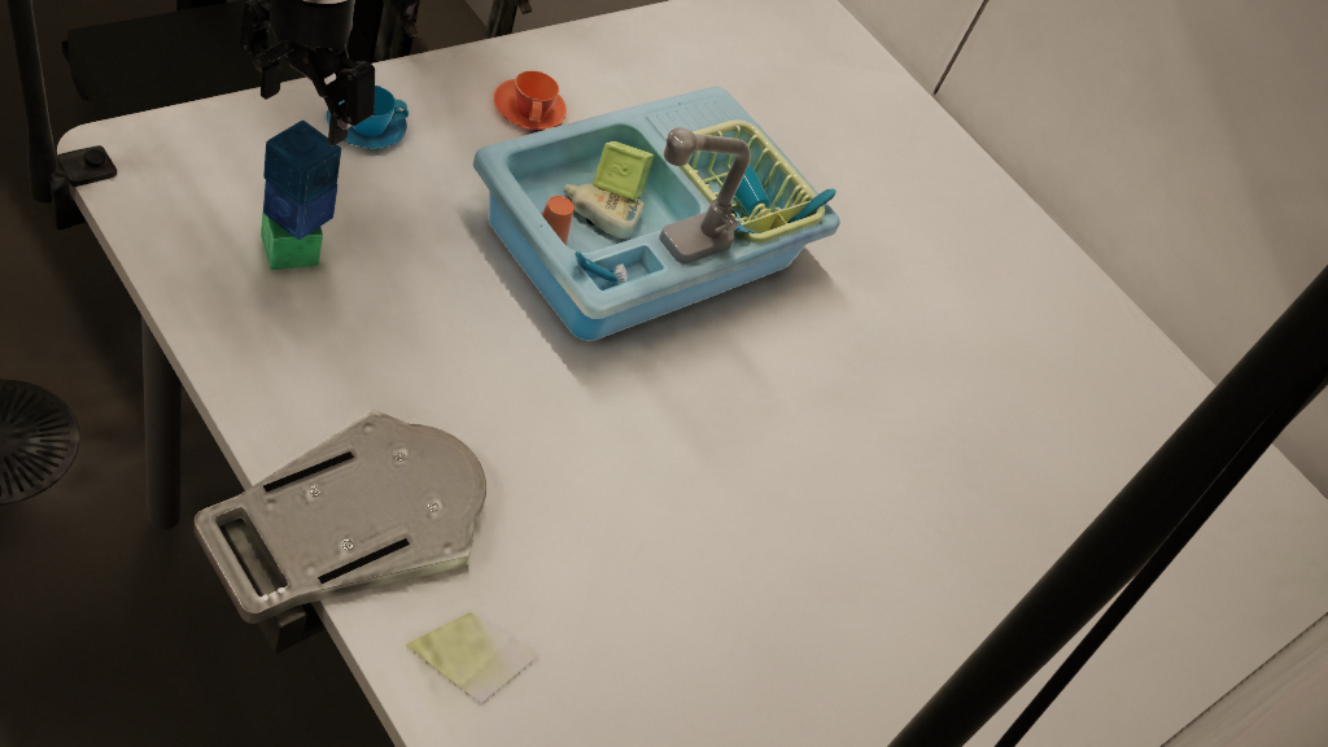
Comparing the yellow green dish rack at pixel column 763, row 222 and the grey metal plate at pixel column 415, row 486, the smaller distance from the camera belongs to the grey metal plate.
Tip to tip, the grey metal plate at pixel column 415, row 486 measures about 28 cm.
The green block at pixel column 620, row 173 sits 158 cm from the camera.
Of the yellow sticky note and the grey toy faucet, nearest the camera position is the yellow sticky note.
